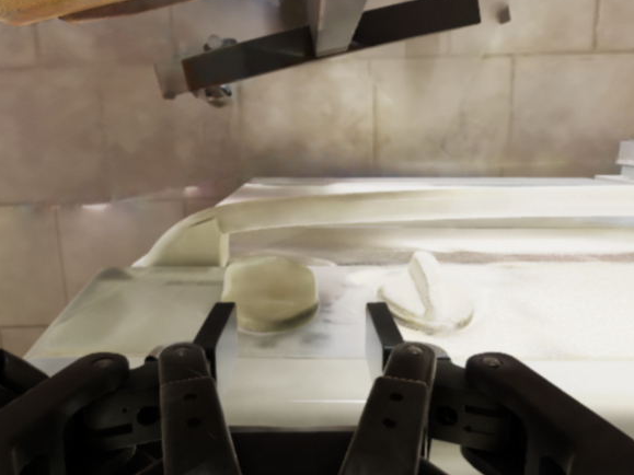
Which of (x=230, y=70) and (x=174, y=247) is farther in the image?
(x=230, y=70)

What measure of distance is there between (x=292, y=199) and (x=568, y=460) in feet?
0.845

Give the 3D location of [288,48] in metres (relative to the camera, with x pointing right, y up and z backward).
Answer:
(-0.056, 0.368, -0.911)

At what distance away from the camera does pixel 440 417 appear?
4.93 inches

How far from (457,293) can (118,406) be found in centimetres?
20.2

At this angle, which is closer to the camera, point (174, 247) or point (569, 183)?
point (174, 247)

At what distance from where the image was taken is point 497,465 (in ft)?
0.384

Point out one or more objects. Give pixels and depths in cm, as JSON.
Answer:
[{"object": "burner knob", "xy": [287, 305], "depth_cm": 26.0}]

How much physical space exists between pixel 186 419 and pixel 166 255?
0.818 ft

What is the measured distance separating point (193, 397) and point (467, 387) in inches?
2.61

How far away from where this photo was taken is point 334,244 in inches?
15.77

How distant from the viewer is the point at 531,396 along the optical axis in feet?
0.348

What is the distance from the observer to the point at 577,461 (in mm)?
86

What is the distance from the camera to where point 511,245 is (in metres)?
0.403

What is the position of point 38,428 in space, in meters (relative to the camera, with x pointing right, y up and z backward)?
(-0.057, -0.039, -0.097)

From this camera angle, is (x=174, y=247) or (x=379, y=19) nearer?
(x=174, y=247)

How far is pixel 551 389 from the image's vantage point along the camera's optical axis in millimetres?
109

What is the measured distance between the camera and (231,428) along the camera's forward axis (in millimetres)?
101
